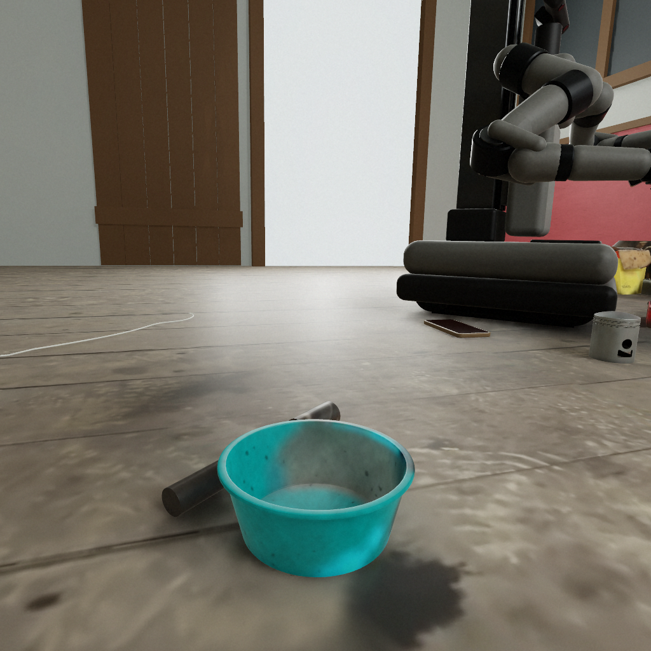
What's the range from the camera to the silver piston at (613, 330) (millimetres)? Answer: Its depth is about 741 millimetres.
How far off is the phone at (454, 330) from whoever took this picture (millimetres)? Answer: The depth is 946 millimetres.
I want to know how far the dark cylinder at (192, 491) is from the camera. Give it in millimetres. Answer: The camera is 318 millimetres from the dark cylinder at (192, 491).
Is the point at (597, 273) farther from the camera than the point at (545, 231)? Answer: nope
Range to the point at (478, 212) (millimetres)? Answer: The camera is 1195 millimetres from the point at (478, 212).
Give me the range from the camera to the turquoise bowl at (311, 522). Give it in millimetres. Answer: That's 245 millimetres.
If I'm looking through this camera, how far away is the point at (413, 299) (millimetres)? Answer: About 1159 millimetres from the camera.
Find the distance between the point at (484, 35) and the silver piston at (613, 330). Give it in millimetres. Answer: I get 848 millimetres.
